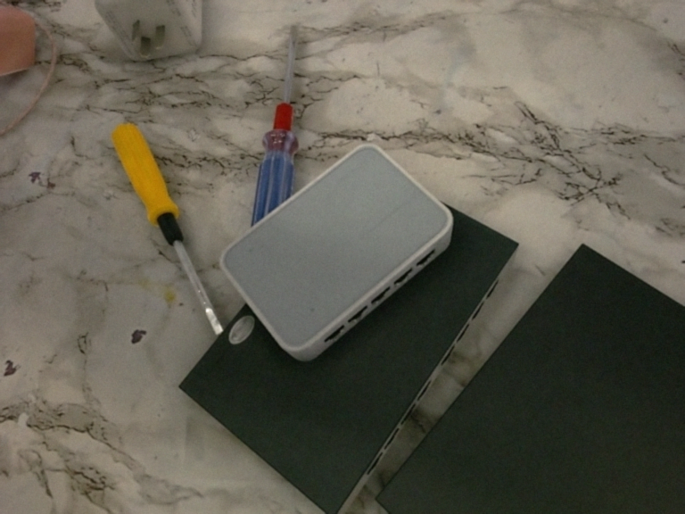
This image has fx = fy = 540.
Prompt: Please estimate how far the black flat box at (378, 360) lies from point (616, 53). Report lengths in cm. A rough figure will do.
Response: 25 cm

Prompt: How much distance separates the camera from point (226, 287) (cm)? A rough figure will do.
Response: 32 cm

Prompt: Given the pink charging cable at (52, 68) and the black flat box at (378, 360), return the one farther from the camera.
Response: The pink charging cable

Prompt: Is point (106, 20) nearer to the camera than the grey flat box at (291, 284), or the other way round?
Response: The grey flat box at (291, 284)

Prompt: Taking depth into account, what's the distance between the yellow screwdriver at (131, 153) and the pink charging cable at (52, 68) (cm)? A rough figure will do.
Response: 14 cm

